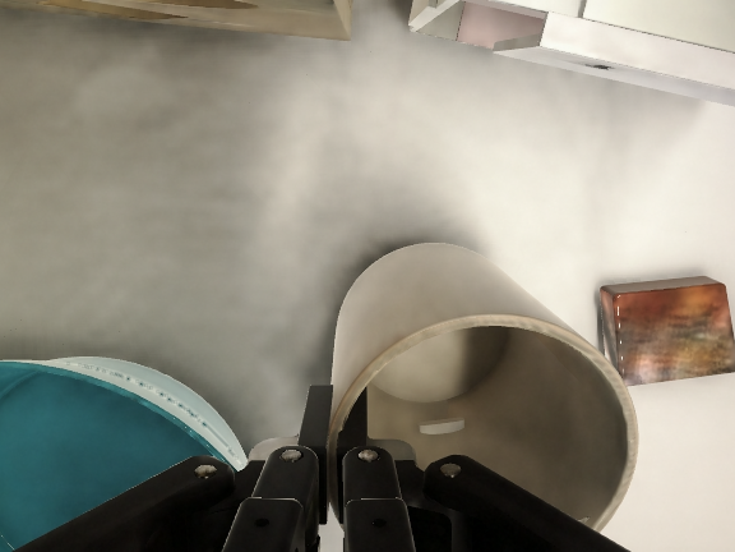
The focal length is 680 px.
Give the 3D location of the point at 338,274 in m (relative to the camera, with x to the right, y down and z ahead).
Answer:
(-0.012, -0.001, 0.271)

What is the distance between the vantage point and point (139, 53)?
9.73 inches

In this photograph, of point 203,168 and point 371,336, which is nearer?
point 371,336

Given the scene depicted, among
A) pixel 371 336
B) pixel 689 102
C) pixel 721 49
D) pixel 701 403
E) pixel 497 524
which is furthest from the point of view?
pixel 701 403

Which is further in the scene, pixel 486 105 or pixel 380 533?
pixel 486 105

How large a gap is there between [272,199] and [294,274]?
0.03 metres

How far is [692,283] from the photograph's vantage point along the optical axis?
0.26 meters

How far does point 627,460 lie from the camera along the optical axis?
0.18 meters

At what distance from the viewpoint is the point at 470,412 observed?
0.879 ft

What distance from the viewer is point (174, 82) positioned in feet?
0.82

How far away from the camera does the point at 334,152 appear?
25.7cm

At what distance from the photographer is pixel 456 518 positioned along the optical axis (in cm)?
14.6

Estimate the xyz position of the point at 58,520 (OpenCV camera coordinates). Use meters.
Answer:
(-0.138, 0.109, 0.301)

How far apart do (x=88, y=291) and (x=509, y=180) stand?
0.568 feet

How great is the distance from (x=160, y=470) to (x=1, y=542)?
8.2 centimetres

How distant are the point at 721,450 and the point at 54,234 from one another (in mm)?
293

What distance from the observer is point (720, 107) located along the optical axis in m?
0.25
